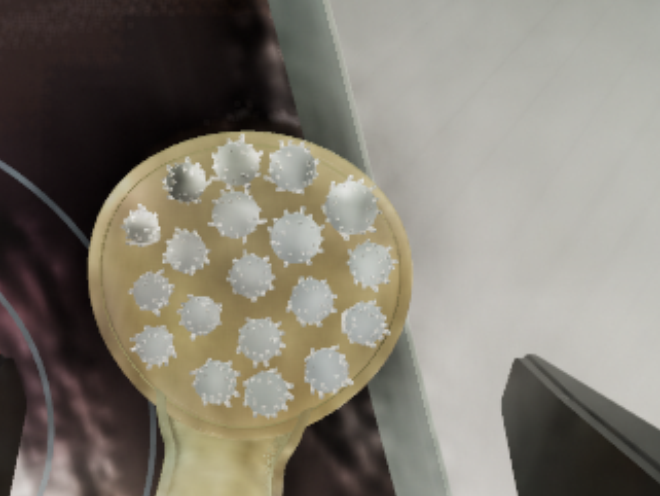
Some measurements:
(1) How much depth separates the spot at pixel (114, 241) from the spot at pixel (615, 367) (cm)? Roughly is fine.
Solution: About 3 cm.
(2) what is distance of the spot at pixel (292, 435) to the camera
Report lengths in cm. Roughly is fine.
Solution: It's roughly 13 cm from the lens.
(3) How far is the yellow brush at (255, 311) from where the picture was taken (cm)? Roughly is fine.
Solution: Around 13 cm.
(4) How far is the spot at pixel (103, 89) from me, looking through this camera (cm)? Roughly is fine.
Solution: Close to 13 cm.
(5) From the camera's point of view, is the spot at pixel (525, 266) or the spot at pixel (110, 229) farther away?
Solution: It would be the spot at pixel (525, 266).
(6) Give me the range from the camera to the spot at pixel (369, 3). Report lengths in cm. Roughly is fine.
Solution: 14 cm.
